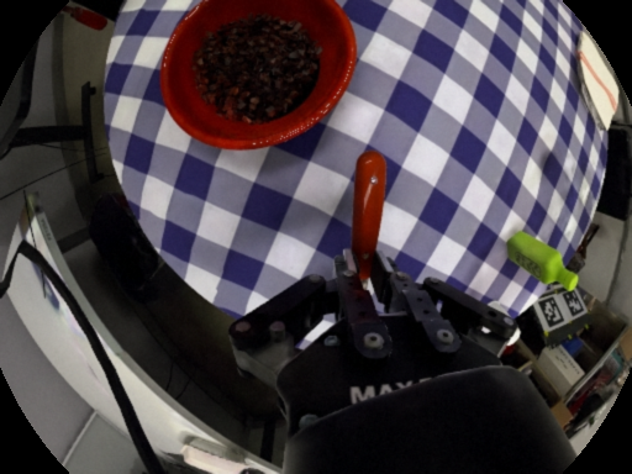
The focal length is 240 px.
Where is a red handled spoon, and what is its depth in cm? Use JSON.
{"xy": [363, 209], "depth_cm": 14.4}
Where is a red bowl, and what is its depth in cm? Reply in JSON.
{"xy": [228, 135], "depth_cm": 17.2}
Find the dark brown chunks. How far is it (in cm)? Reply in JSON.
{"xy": [240, 94], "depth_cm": 18.0}
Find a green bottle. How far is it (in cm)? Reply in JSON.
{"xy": [532, 259], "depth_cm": 20.0}
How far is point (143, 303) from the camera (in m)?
1.15
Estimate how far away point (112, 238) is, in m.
0.69
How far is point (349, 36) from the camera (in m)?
0.13
